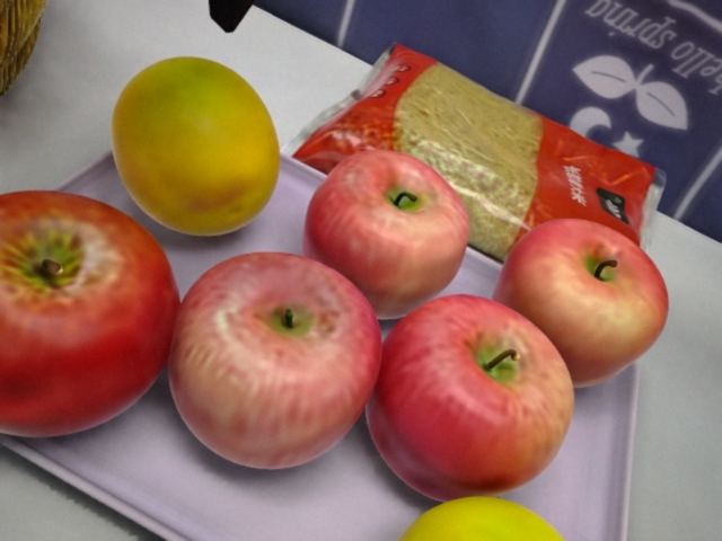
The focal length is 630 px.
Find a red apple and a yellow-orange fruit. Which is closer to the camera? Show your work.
Red apple: at (434, 405), depth ~ 22.4 cm
Yellow-orange fruit: at (214, 140), depth ~ 27.5 cm
Depths: 22.4 < 27.5
Closer: red apple
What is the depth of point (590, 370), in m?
0.290
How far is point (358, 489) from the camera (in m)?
0.255
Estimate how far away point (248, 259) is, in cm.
23.7
